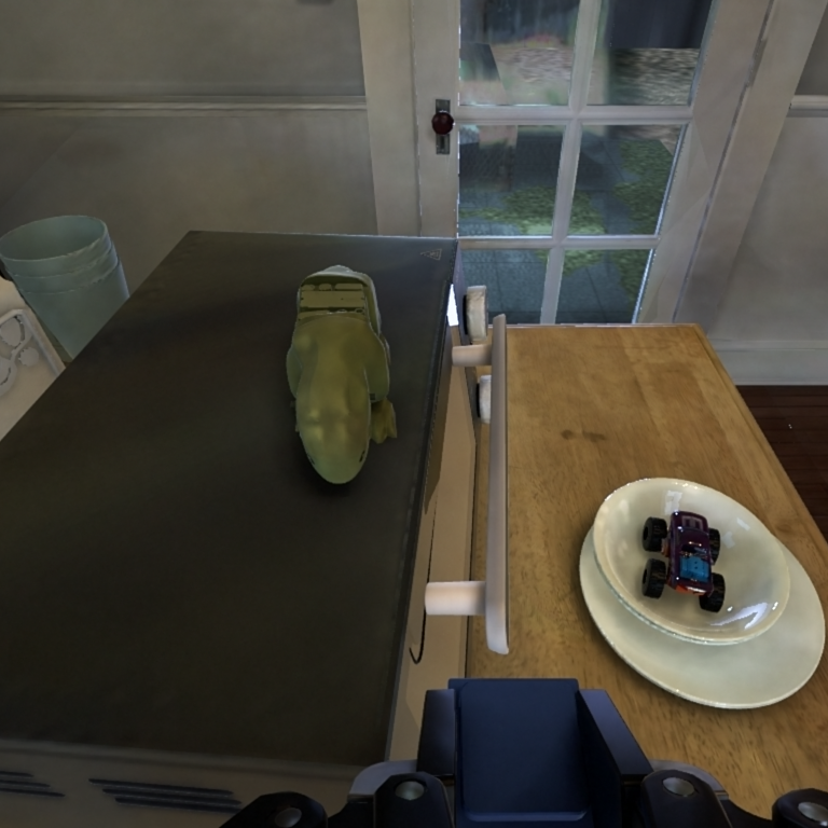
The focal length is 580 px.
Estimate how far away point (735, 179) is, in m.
1.562
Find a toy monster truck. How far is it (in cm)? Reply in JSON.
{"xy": [684, 536], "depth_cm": 40.8}
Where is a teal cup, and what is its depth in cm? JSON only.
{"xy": [45, 238], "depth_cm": 55.7}
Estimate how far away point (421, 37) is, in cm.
134.5
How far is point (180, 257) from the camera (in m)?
0.406
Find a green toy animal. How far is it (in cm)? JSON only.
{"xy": [328, 366], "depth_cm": 23.5}
